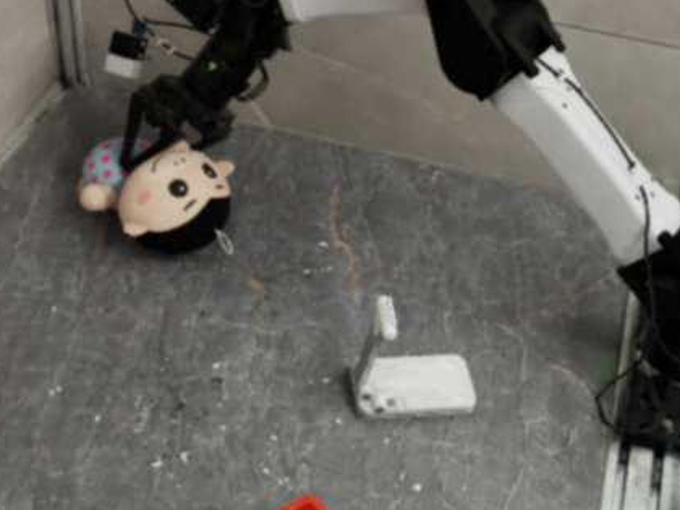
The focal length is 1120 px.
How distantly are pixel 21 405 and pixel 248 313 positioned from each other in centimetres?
23.8

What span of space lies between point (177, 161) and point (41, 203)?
18.9cm

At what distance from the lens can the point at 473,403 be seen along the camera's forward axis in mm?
1030

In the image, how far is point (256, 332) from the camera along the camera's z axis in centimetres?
109.9

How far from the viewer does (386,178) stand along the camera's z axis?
4.265 feet

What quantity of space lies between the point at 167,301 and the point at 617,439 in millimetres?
454

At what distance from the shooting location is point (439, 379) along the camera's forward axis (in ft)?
3.441

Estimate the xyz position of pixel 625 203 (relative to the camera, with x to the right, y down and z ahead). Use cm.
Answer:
(24.9, -4.5, 98.0)

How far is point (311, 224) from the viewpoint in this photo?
1.230 metres

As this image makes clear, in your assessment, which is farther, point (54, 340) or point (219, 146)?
point (219, 146)

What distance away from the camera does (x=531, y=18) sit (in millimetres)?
983

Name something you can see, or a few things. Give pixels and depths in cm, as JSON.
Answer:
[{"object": "white plastic holder", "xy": [391, 384], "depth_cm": 104.0}]

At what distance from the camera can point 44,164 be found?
1.280 m

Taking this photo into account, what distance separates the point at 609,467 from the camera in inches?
39.44

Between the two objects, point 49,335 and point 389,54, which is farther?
point 389,54

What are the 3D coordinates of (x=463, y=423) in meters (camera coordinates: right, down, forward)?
(0.113, 0.154, 1.028)

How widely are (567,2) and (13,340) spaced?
68.4cm

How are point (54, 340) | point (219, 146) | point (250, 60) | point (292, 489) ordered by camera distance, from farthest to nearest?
point (219, 146), point (250, 60), point (54, 340), point (292, 489)
